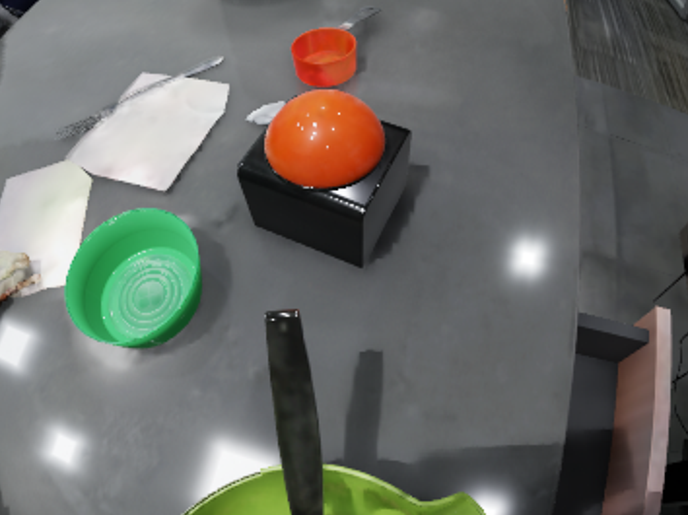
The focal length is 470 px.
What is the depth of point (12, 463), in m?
0.321
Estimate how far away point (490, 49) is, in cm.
51.2
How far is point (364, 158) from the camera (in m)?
0.315
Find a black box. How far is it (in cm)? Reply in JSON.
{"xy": [317, 193], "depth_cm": 32.7}
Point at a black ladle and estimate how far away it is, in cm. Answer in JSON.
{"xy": [290, 379], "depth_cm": 22.6}
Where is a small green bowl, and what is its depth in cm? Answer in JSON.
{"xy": [156, 278], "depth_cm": 38.7}
